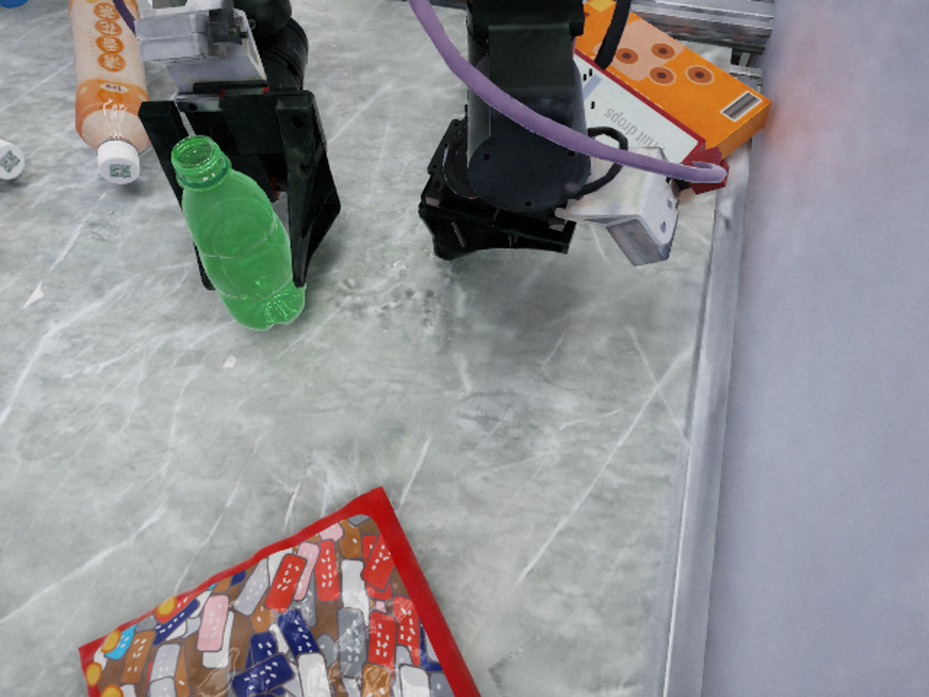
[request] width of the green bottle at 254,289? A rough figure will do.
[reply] approximately 5 cm
